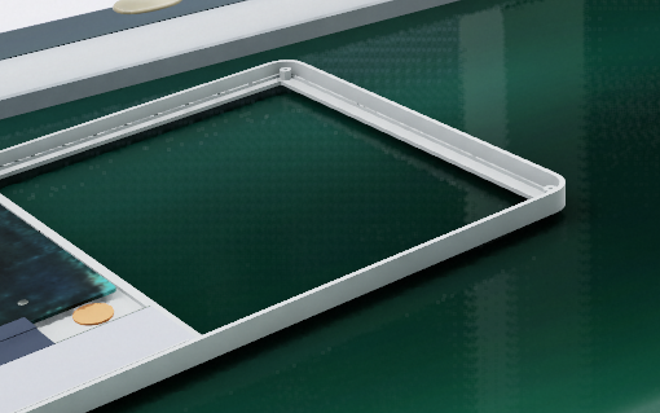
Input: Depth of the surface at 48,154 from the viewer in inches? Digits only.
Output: 25.2
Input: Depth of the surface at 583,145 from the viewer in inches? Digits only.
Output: 24.6
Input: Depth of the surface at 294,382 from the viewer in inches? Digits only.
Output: 19.3
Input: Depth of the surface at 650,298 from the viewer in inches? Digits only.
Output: 20.5
